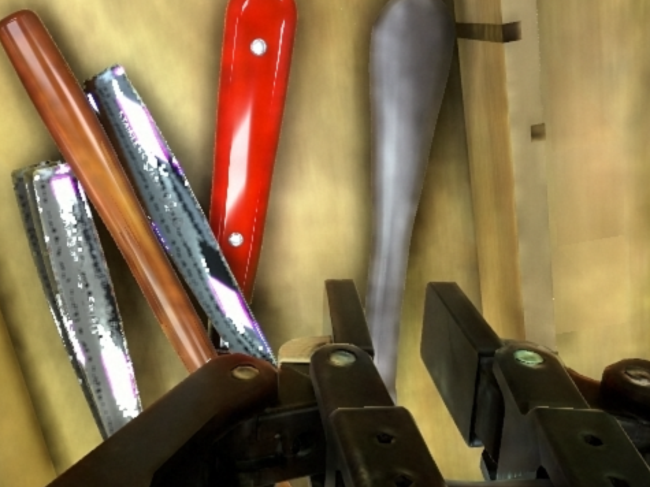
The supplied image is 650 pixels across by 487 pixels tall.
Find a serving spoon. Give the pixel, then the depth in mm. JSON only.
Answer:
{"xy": [196, 264], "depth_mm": 174}

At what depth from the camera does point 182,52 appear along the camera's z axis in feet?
0.551

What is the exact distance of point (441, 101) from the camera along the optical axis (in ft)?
0.569

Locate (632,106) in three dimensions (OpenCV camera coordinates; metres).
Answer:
(0.081, -0.036, 0.184)

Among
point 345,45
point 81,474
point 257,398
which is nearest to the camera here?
point 81,474

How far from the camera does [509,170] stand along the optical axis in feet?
0.501

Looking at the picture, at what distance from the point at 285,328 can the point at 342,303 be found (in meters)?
0.048

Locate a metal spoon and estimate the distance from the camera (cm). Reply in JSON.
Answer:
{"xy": [74, 220], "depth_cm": 16.6}

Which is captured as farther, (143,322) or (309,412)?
(143,322)

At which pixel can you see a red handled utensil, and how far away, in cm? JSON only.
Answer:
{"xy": [252, 140], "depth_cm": 16.8}

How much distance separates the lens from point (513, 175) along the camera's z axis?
0.496 ft

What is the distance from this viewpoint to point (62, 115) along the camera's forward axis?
0.520ft

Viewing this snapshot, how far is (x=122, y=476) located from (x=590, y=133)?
0.151m

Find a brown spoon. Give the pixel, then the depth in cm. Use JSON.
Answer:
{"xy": [52, 95], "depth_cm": 15.7}

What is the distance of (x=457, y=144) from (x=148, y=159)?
83mm

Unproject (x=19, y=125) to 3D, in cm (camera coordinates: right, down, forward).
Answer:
(-8.2, -3.2, 17.0)

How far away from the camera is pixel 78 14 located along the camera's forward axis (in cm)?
16.2

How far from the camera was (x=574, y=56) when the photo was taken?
0.584 ft

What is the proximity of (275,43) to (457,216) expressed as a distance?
70 millimetres

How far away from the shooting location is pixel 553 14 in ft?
0.571

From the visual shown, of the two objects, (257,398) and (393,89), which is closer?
(257,398)

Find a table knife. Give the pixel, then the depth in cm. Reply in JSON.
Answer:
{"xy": [420, 62], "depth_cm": 16.7}
